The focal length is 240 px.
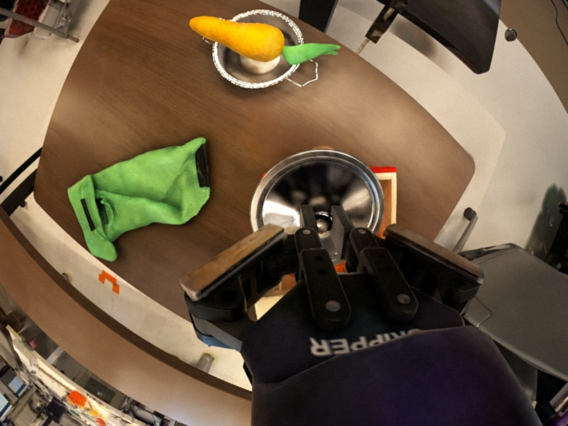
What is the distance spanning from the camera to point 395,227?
0.122 metres

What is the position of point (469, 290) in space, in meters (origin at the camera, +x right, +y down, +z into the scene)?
(0.079, 0.033, 0.079)

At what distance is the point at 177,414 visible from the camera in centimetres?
23.5

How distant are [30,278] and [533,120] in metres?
2.188

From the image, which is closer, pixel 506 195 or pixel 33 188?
pixel 33 188

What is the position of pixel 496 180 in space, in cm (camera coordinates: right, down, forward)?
(119.2, -18.2, 99.7)

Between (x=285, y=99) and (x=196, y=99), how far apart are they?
0.355ft

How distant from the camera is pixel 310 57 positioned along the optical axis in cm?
21.6

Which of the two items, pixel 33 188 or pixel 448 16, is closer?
pixel 448 16

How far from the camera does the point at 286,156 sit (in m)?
0.280

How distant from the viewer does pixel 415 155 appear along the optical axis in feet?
0.918

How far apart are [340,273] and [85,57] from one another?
443 mm

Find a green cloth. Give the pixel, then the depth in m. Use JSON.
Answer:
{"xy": [124, 206], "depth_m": 0.273}

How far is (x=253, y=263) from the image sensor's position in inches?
4.04

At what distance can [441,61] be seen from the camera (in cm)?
85.3

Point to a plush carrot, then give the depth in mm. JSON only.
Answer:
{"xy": [260, 35], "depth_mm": 190}

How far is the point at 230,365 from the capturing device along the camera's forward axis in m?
1.255

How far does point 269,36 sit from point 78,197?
326mm

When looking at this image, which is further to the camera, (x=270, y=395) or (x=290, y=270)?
(x=290, y=270)
